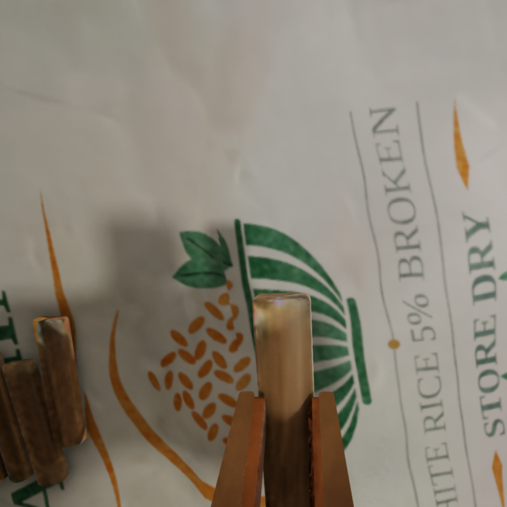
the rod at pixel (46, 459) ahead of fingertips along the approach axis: 4.2cm
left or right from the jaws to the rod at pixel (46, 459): left
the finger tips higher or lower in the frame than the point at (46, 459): higher
